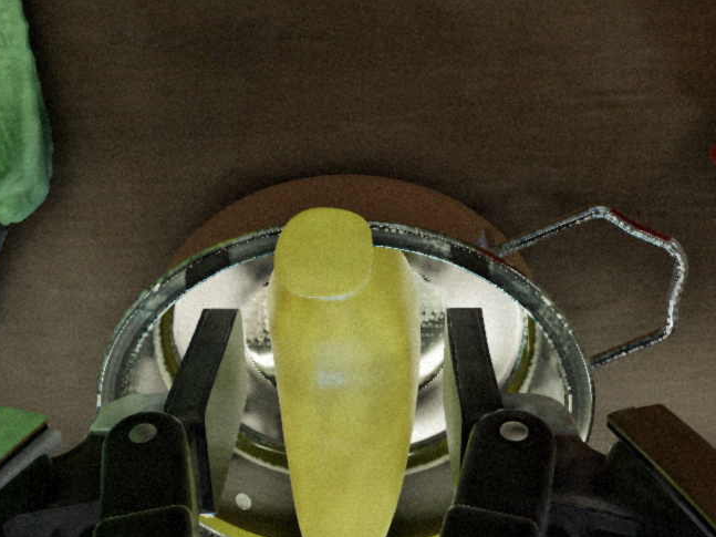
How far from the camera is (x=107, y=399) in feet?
0.523

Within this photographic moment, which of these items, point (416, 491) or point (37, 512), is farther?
point (416, 491)

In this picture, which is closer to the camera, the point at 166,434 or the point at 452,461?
the point at 166,434

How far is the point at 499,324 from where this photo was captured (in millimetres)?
187

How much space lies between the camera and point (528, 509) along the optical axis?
0.345 ft

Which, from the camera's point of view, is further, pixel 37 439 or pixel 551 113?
pixel 551 113

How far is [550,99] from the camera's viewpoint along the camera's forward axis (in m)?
0.156

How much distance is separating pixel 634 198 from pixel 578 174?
0.55 inches

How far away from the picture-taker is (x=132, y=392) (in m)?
0.167

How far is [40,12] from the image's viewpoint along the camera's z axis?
0.483 feet

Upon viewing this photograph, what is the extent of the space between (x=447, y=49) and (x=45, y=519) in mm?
104

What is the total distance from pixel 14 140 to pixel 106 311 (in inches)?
1.83

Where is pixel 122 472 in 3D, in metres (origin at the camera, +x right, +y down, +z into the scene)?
(-0.033, 0.028, 0.114)

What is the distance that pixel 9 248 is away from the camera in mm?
176

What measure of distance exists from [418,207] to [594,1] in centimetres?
4.9

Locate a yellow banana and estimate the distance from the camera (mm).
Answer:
(327, 306), 138 mm

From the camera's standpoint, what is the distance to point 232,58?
0.152m

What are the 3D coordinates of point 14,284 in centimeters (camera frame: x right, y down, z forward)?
(-7.6, 0.3, 18.2)
